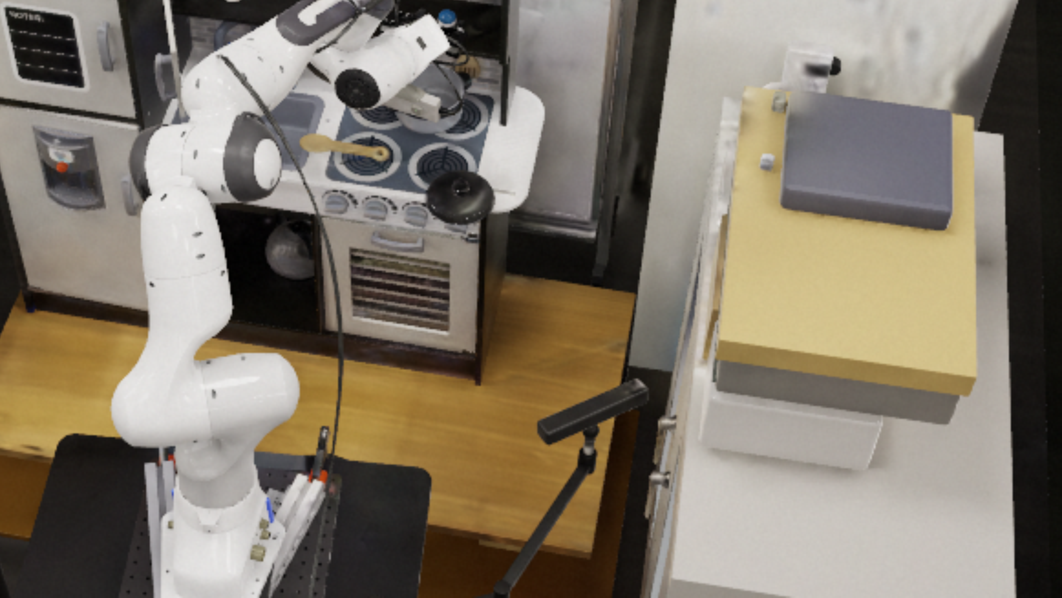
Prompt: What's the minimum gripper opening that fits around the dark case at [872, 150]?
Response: 0.23 m.

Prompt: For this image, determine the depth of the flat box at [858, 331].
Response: 2.43 m.

